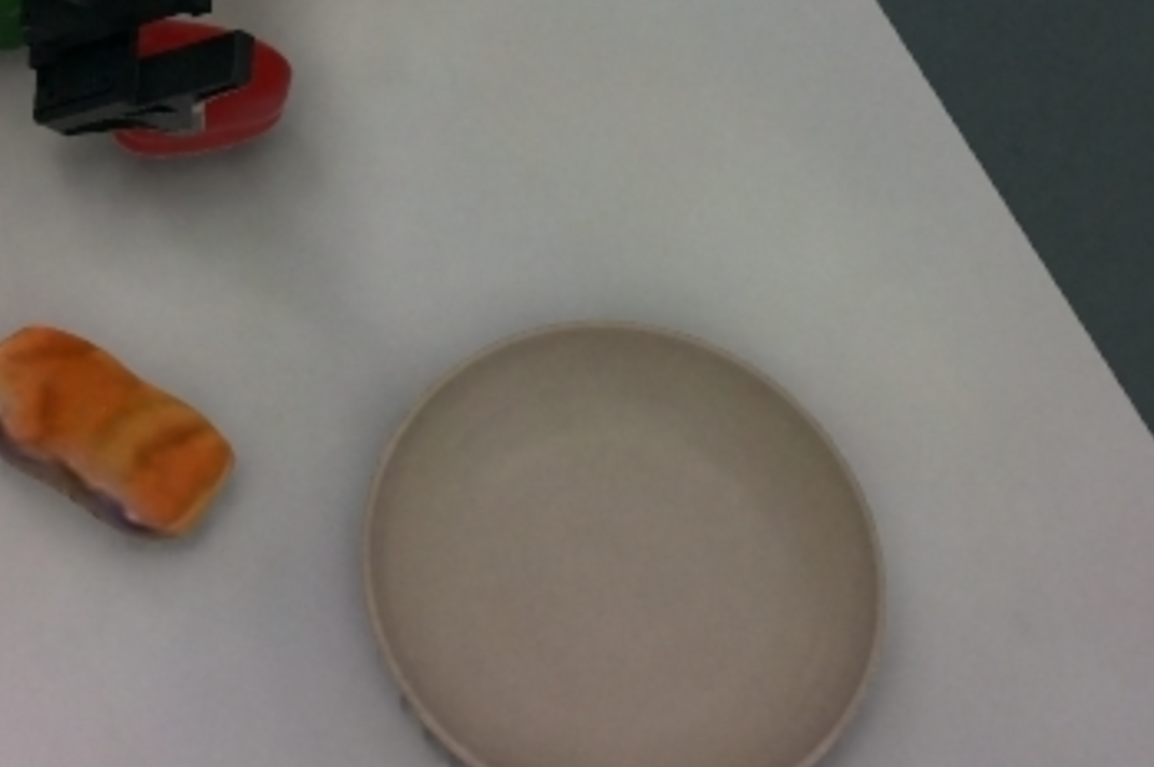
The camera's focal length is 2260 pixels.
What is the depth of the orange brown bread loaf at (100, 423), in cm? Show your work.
True size ≈ 5.7 cm
Edges: (58, 492), (132, 374)
Size in pixels = sqrt((132 - 58)^2 + (492 - 374)^2) = 139 px
Depth = focal length * true size / size in pixels = 2260 * 5.7 / 139 = 92.7 cm
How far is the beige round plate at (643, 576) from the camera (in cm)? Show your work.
True size ≈ 22.1 cm
Edges: (361, 557), (882, 557)
Size in pixels = 882 - 361 = 521 px
Depth = focal length * true size / size in pixels = 2260 * 22.1 / 521 = 95.9 cm
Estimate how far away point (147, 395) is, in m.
0.927
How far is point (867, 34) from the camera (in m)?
1.139
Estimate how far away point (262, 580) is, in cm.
93.4
